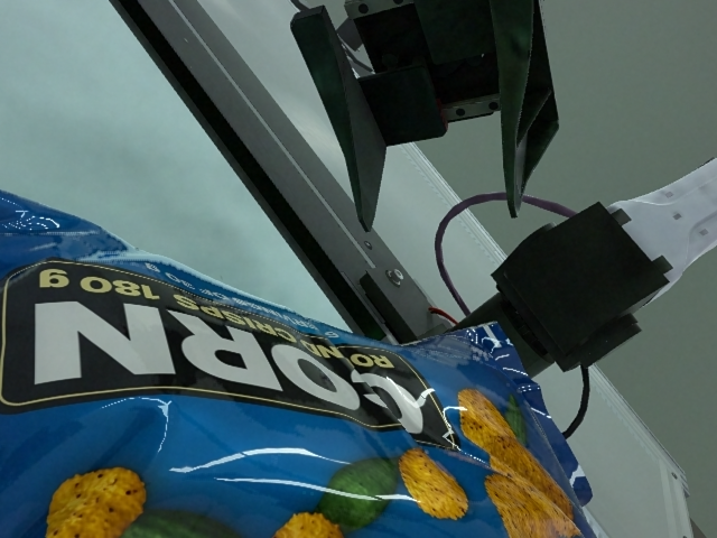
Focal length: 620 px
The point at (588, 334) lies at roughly 369 millimetres from the camera.
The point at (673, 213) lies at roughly 395 millimetres from the camera.
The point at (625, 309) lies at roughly 365 millimetres from the camera.
